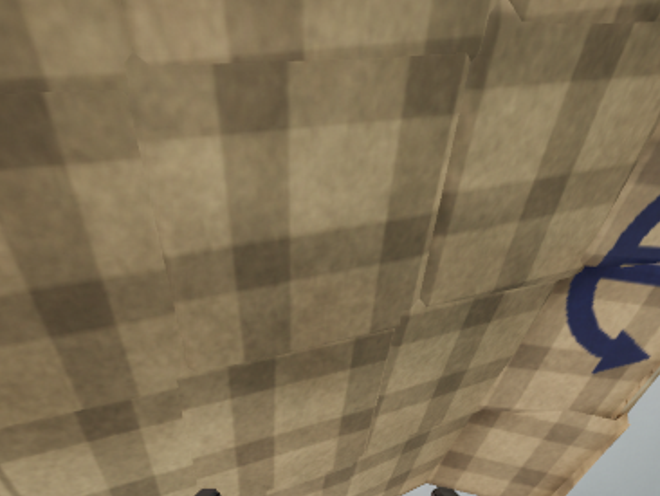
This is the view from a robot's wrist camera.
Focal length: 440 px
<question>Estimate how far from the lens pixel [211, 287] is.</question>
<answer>106 mm</answer>
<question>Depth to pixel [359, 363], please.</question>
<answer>144 mm</answer>
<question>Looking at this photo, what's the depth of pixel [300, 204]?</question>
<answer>103 mm</answer>
